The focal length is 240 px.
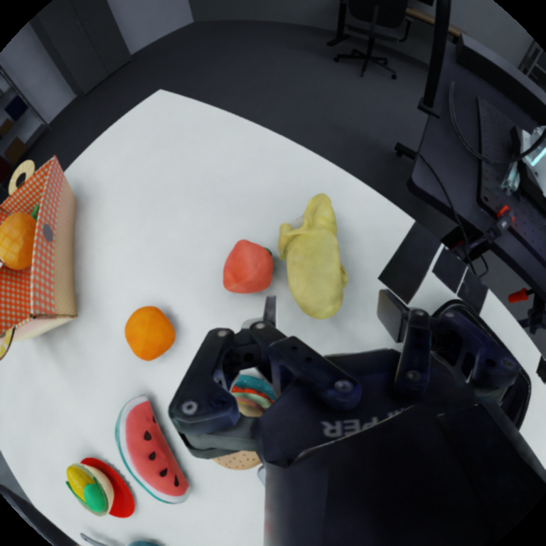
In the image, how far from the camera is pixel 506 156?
0.944 feet

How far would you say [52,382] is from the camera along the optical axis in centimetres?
23.4

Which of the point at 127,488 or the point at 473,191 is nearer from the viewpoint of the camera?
the point at 127,488

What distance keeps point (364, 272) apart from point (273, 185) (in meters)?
0.159

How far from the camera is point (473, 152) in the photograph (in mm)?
284

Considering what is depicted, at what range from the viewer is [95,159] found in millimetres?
356

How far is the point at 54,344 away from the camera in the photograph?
0.827ft

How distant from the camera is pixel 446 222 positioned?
113.5 cm

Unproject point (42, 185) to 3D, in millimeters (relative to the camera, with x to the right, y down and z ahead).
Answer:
(-393, -148, 258)

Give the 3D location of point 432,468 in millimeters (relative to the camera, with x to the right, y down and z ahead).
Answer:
(26, 31, 24)

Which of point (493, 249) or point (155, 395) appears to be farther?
point (493, 249)

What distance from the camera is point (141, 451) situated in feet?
0.578

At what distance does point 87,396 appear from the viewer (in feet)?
0.756

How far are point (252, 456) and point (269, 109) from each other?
183.9 centimetres

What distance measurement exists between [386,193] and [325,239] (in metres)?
1.226

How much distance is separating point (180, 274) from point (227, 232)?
0.075 m

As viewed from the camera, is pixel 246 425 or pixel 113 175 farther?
pixel 113 175
